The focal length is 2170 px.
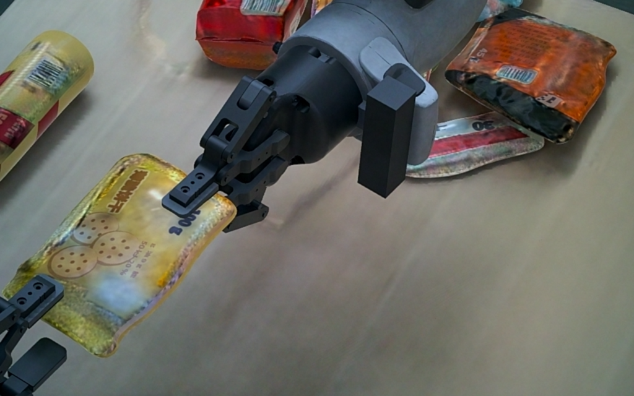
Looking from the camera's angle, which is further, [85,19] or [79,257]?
[85,19]

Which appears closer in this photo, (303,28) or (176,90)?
(303,28)

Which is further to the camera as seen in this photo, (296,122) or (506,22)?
(506,22)

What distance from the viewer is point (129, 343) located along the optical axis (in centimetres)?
166.4

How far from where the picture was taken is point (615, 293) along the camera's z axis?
173.1 cm

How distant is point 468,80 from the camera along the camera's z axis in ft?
6.036

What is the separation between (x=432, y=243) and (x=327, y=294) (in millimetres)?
104

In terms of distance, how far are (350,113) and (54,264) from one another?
24.9cm

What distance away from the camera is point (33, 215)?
5.737ft

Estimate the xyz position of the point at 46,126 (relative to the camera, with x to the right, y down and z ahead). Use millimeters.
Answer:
(-223, -59, 1785)

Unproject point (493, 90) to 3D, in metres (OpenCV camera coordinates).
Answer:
(0.149, -0.091, 1.831)

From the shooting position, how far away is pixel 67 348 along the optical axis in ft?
5.434

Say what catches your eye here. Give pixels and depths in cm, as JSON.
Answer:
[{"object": "yellow biscuit packet", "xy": [146, 244], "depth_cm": 144.5}, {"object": "yellow bottle", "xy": [30, 114], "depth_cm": 176.2}]

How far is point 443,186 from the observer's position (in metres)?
1.801

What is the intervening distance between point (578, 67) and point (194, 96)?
1.086ft

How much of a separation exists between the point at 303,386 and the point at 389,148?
0.728ft

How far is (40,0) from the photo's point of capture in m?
1.927

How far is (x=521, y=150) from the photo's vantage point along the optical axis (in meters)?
1.825
